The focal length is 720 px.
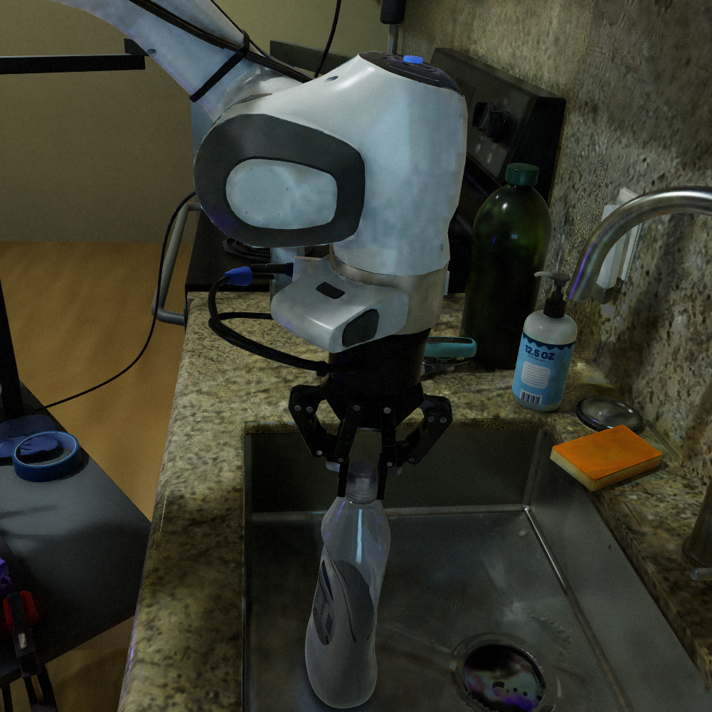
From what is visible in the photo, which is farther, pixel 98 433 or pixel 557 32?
pixel 98 433

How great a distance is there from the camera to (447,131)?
0.448 meters

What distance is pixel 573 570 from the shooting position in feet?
2.844

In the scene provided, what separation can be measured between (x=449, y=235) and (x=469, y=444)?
69.4 cm

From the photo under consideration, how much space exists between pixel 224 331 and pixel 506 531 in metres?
0.608

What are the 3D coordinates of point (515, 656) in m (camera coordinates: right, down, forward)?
(0.180, 0.339, 0.811)

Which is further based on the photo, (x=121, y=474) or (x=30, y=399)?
(x=121, y=474)

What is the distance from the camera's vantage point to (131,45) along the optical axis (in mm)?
956

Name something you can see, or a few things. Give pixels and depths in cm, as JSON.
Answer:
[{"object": "clear bottle", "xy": [360, 533], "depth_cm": 62.1}, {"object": "small soap bottle", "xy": [547, 388], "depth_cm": 92.6}, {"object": "orange sponge", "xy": [620, 449], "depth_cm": 85.1}, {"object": "sink faucet spout", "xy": [605, 239], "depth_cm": 68.0}]

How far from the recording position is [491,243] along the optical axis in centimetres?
96.2

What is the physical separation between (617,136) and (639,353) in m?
0.308

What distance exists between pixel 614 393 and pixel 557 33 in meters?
0.626

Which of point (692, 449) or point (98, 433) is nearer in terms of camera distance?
point (692, 449)

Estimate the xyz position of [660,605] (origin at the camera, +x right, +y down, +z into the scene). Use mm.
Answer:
(292, 240, 689)

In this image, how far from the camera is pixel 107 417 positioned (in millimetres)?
2365

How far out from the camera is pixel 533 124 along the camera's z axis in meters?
1.162

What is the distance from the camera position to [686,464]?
2.789ft

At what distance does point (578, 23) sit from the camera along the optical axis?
112.2cm
